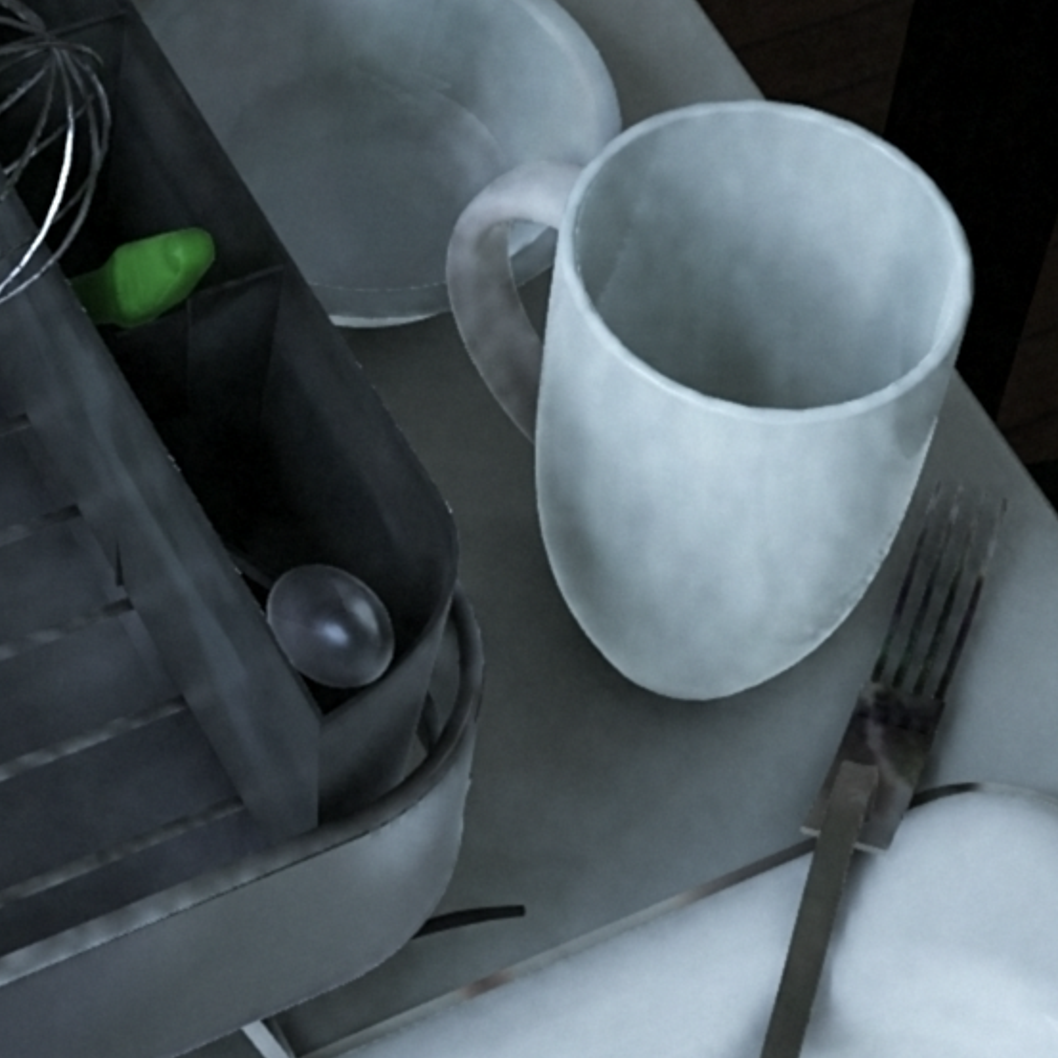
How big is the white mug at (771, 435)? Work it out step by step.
True size ≈ 13.1 cm
Endpoints: (648, 118), (843, 620)
Apparent size = √((843 − 648)² + (620 − 118)²) = 539 px
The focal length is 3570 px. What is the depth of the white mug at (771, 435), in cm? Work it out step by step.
Distance from the camera = focal length × true size / apparent size = 3570 × 13.1 / 539 = 86.8 cm
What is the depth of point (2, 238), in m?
0.810
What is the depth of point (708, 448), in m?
0.794
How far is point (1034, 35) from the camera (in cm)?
151.1
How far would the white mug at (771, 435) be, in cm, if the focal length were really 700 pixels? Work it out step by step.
Distance from the camera = focal length × true size / apparent size = 700 × 13.1 / 539 = 17.0 cm
